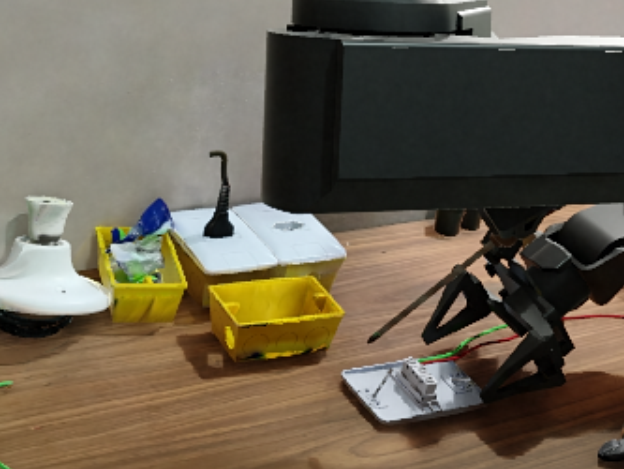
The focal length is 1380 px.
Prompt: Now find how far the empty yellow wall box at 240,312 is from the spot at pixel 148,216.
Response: about 0.14 m

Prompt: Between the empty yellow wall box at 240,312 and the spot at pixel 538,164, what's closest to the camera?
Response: the spot at pixel 538,164

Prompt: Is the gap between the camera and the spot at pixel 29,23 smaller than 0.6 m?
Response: no

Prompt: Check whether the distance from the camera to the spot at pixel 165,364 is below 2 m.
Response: yes

